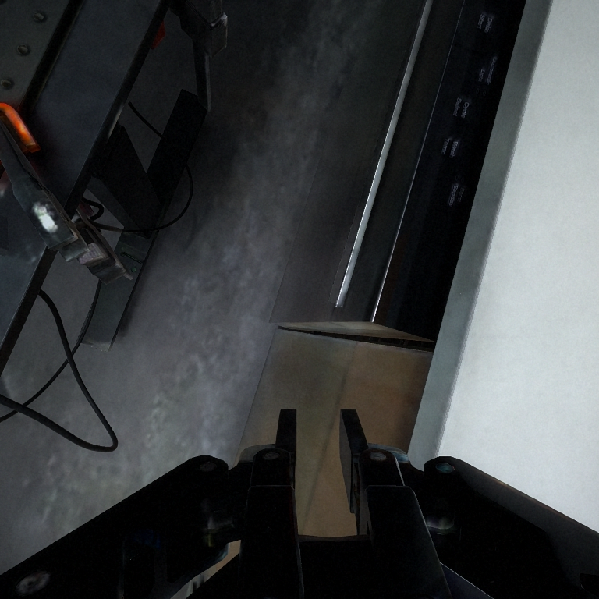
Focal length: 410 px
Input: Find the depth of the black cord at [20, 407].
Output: About 27.6 centimetres
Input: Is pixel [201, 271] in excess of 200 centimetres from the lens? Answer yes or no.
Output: No
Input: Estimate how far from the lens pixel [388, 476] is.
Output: About 11.3 centimetres
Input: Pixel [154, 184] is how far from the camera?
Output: About 93.3 centimetres
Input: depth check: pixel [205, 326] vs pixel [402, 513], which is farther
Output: Pixel [205, 326]
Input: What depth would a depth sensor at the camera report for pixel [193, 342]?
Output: About 102.8 centimetres
